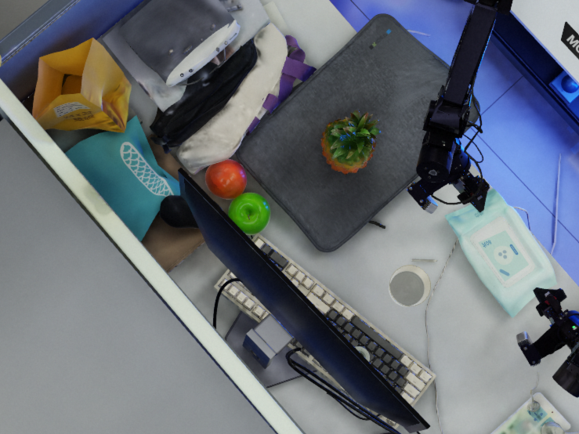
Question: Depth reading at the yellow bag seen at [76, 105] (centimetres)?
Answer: 441

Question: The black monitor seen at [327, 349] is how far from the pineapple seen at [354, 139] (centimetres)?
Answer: 51

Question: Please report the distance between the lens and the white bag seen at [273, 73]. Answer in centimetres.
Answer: 460

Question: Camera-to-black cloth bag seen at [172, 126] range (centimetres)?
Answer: 456

